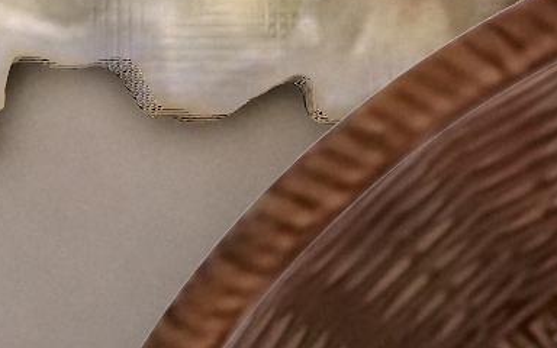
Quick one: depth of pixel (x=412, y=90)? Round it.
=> 5in
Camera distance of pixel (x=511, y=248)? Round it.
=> 8in
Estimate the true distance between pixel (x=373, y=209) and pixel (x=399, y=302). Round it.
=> 1in
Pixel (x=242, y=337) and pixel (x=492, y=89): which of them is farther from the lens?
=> pixel (x=242, y=337)
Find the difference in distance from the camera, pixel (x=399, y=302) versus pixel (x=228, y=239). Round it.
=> 2in
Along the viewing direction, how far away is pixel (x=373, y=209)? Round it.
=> 7in
